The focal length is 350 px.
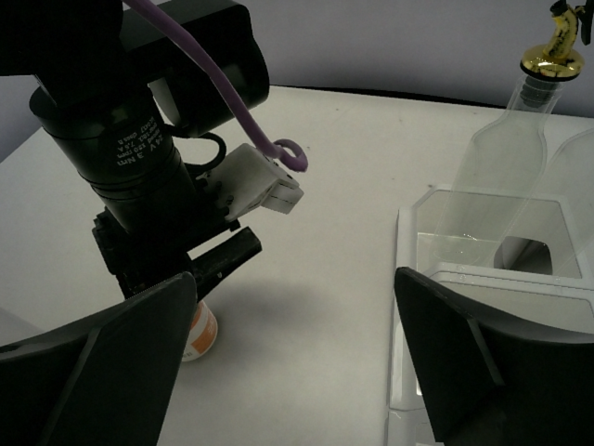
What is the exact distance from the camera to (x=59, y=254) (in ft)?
1.646

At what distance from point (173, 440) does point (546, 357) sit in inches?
14.97

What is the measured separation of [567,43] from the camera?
0.668 ft

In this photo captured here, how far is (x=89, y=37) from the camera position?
0.486 feet

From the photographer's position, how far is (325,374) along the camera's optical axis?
1.207 ft

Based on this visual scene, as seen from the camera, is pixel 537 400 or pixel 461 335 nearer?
pixel 537 400

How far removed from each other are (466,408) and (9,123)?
849 millimetres

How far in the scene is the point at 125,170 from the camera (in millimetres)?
205

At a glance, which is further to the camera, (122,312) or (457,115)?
(457,115)

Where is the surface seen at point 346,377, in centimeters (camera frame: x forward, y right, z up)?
(36.4, 5.3, -16.2)

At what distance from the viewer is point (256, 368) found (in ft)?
1.246

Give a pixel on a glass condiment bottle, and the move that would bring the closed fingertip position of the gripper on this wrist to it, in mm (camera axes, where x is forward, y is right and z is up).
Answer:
[512,141], offset (111, 163, 77)

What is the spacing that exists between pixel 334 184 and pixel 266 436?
339 millimetres

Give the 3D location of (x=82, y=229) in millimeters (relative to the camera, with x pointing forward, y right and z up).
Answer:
(525, -306, -10)

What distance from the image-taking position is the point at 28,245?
0.516 m

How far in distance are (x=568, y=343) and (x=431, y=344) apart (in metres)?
0.058

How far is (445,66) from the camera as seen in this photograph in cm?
62.5

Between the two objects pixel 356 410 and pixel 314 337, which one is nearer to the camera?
pixel 356 410
